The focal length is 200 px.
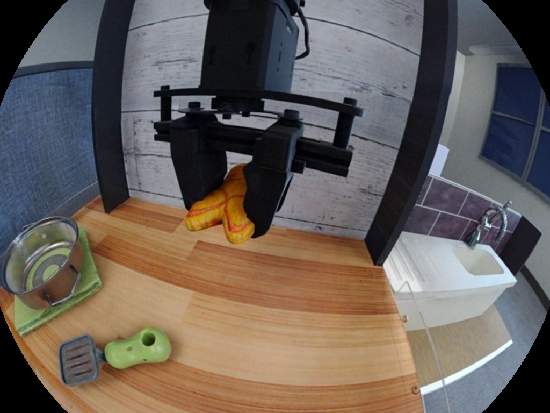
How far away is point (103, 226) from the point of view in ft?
0.58

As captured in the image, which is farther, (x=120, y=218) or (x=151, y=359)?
(x=120, y=218)

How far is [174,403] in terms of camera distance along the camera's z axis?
6.6 cm

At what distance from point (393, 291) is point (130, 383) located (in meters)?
0.23

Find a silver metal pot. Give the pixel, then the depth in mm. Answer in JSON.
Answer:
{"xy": [50, 230], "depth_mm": 113}

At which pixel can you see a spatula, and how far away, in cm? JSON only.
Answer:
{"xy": [147, 350], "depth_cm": 7.8}

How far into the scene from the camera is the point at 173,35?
0.14 metres

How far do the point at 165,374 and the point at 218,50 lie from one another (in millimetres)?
171

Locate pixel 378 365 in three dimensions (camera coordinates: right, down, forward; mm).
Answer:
(76, 116, 102)

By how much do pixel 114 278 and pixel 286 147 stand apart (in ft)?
0.58

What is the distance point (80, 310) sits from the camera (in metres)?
0.09

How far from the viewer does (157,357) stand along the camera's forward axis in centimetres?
7.9

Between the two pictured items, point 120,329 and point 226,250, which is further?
point 226,250

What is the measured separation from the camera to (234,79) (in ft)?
0.21

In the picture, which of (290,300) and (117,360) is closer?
(117,360)

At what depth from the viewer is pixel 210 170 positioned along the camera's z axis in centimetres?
9.4

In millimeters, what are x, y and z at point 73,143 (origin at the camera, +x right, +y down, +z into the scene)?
(-322, -101, 195)

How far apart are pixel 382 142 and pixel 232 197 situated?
0.536 ft

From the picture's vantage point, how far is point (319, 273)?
181mm
